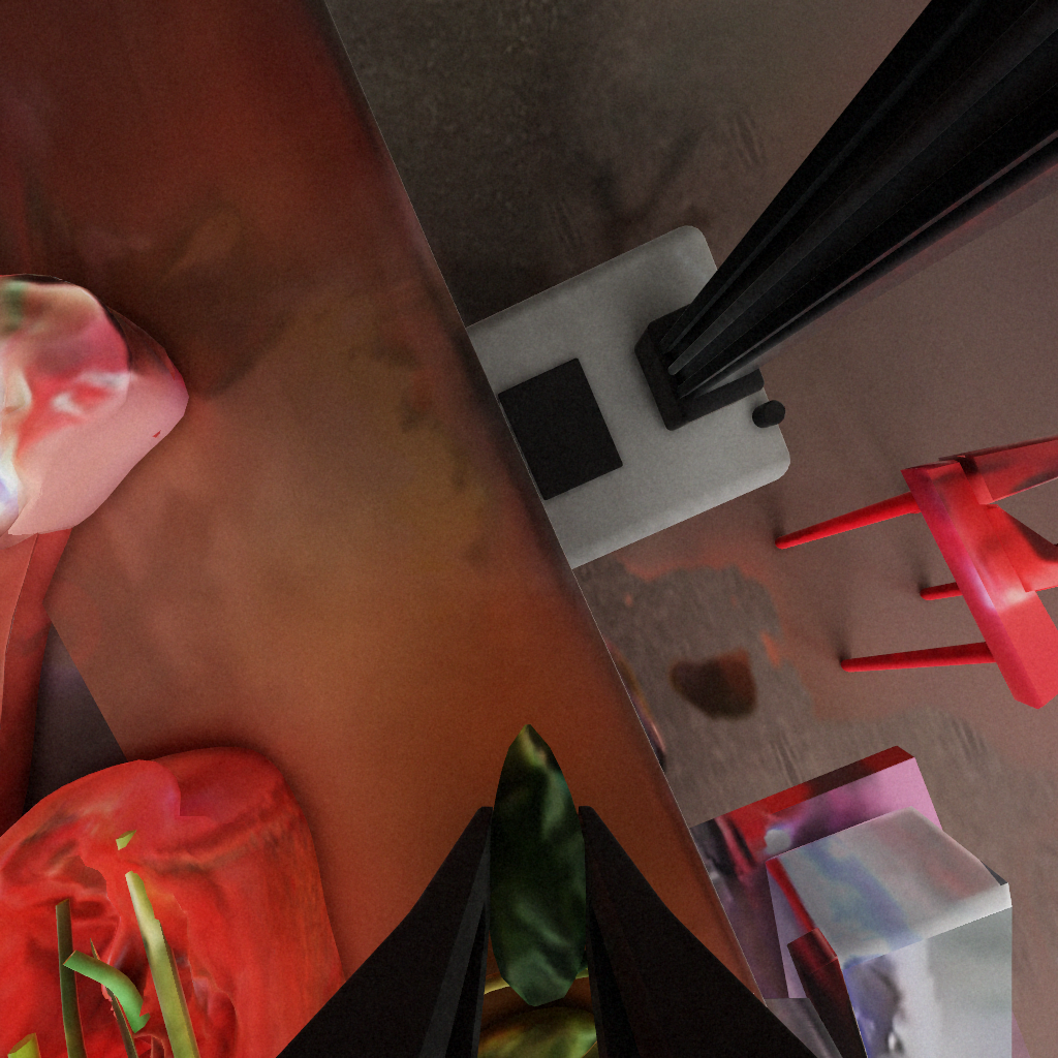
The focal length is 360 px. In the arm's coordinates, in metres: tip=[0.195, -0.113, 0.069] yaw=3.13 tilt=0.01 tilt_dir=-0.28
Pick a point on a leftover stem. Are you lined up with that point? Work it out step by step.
Leftover stem: pixel (174, 1009)
Going straight down, the gripper lands at: (534, 697)
Offset right in the picture ≈ -0.103 m
Offset up in the picture ≈ -0.071 m
Picture right, in the arm's axes = (cos(yaw), sin(yaw)) = (cos(3.13), sin(3.13)) = (-1.000, 0.012)
Picture up, in the arm's axes = (-sin(yaw), cos(yaw)) = (-0.012, -1.000)
Move = offset right · picture right + offset up · picture up = -0.103 · (-1.000, 0.012) + (-0.071) · (-0.012, -1.000) = (0.104, 0.070) m
Target = tip + move = (0.195, -0.113) + (0.104, 0.070) = (0.299, -0.043) m
Length of the move = √(0.104² + 0.070²) = 0.125 m
Lined up (within 0.02 m)? 0.125 ≥ 0.02, so no
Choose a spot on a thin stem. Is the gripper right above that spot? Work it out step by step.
Thin stem: pixel (66, 943)
Going straight down, the gripper lands at: (534, 697)
Offset right in the picture ≈ -0.146 m
Offset up in the picture ≈ -0.065 m
Picture right, in the arm's axes = (cos(yaw), sin(yaw)) = (cos(3.13), sin(3.13)) = (-1.000, 0.012)
Picture up, in the arm's axes = (-sin(yaw), cos(yaw)) = (-0.012, -1.000)
Move = offset right · picture right + offset up · picture up = -0.146 · (-1.000, 0.012) + (-0.065) · (-0.012, -1.000) = (0.147, 0.063) m
Target = tip + move = (0.195, -0.113) + (0.147, 0.063) = (0.342, -0.050) m
Length of the move = √(0.147² + 0.063²) = 0.160 m
Lined up (within 0.02 m)? 0.160 ≥ 0.02, so no
